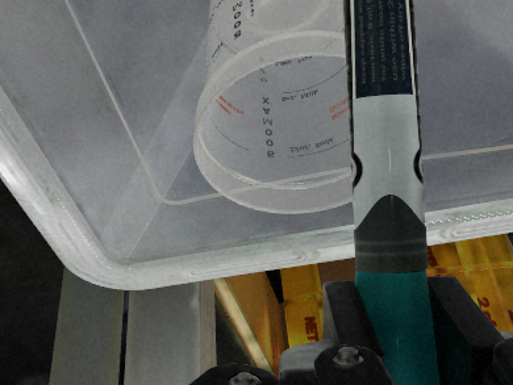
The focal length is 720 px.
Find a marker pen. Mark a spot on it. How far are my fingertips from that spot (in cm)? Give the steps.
Where the fingertips would meet: pixel (387, 318), depth ≈ 17.1 cm
Marker pen: pixel (383, 29), depth ≈ 15.5 cm
Ahead = object depth - fingertip depth = 15.5 - 17.1 = -1.6 cm
Right of the fingertips ≈ -0.4 cm
Down from the fingertips ≈ -6.5 cm
Straight-line distance = √(ahead² + right² + down²) = √((-1.6)² + (-0.4)² + (-6.5)²) = 6.7 cm
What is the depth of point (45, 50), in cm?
38.4
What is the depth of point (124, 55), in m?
0.391
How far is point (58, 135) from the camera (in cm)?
43.2
